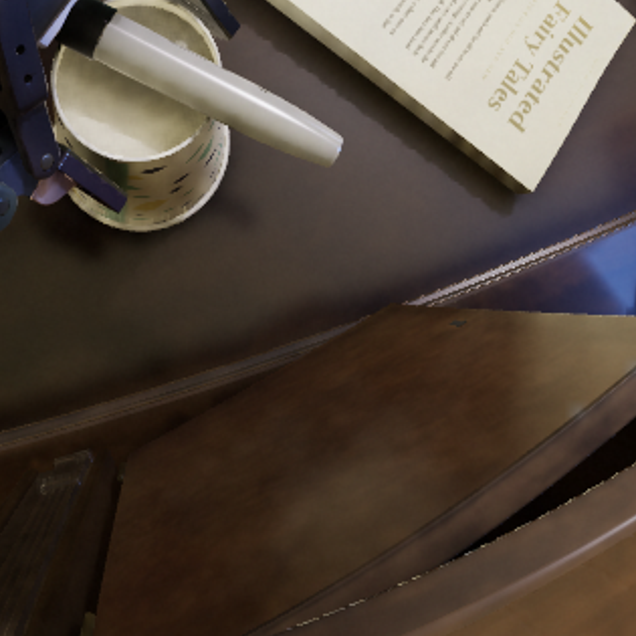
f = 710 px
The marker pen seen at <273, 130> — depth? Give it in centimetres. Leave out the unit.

22.0

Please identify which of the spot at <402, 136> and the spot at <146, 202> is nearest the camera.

spot at <146, 202>

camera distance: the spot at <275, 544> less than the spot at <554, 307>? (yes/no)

yes

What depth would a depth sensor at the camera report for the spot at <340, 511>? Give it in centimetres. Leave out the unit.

15.8

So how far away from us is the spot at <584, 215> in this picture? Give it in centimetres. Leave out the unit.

38.7

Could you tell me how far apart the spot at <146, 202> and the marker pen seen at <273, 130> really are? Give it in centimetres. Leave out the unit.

8.7

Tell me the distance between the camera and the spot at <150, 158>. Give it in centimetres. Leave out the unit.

22.5

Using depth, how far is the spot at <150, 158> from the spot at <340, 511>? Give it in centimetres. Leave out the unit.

13.0

